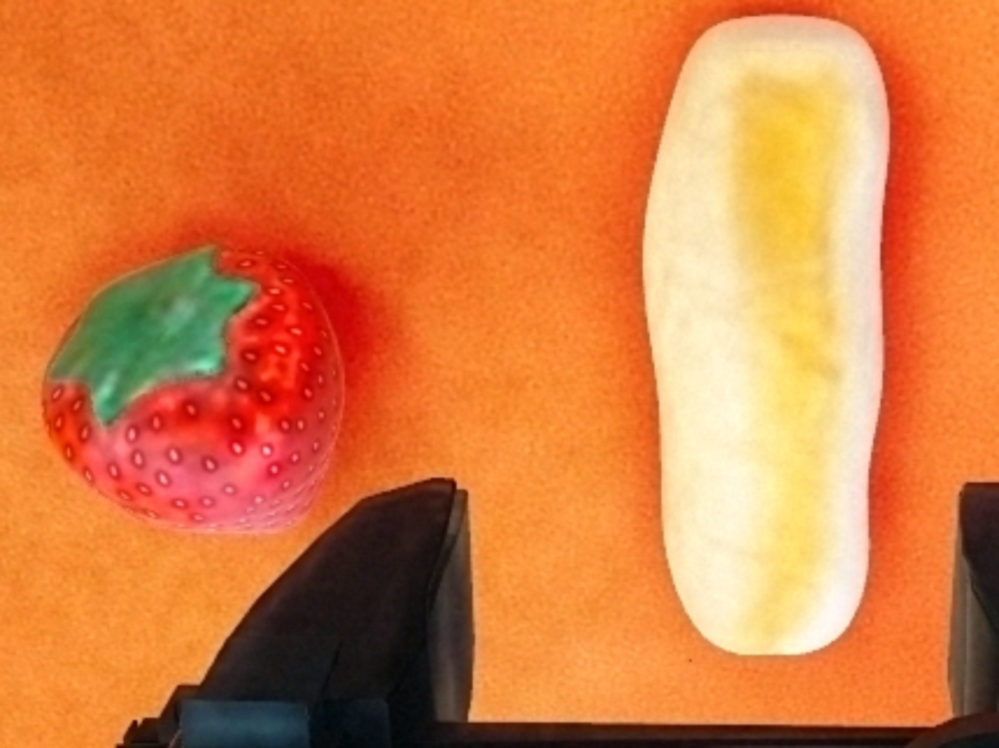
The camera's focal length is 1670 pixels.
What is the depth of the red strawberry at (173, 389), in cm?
22.1
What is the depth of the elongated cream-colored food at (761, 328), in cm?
24.3
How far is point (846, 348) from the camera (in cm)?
23.0
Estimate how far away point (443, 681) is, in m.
0.162
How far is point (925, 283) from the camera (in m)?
0.248
